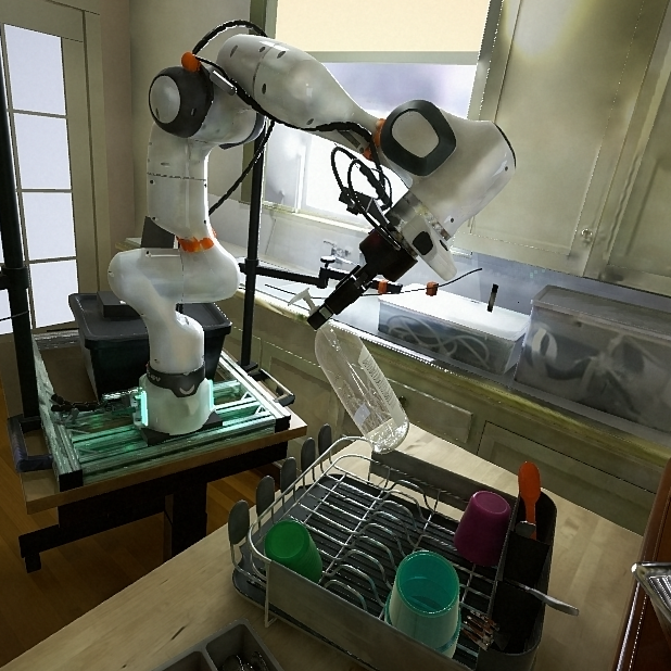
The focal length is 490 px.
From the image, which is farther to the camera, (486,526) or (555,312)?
(555,312)

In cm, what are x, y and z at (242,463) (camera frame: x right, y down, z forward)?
(-22.2, 30.5, 116.4)

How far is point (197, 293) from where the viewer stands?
96.7 centimetres

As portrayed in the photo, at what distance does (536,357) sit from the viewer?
4.646ft

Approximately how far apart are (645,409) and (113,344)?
1.361m

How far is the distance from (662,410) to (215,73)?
1.313 meters

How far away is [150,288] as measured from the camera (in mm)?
916

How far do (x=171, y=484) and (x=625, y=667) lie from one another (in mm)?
872

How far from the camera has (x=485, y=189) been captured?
2.008 ft

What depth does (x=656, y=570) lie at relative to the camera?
50.8 centimetres

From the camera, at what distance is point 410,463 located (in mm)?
827

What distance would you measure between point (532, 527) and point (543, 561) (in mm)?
126

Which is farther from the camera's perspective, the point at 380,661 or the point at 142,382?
the point at 142,382

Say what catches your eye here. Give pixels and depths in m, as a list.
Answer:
- clear bottle (384, 426): 0.702 m
- tall box (607, 363): 1.315 m
- purple cup (475, 531): 0.701 m
- flat box (400, 323): 1.669 m
- green cup (283, 541): 0.598 m

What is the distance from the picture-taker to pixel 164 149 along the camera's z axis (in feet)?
2.809

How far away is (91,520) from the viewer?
1.777 meters

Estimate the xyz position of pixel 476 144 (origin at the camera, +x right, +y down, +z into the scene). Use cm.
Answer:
(17.5, -23.7, 60.3)
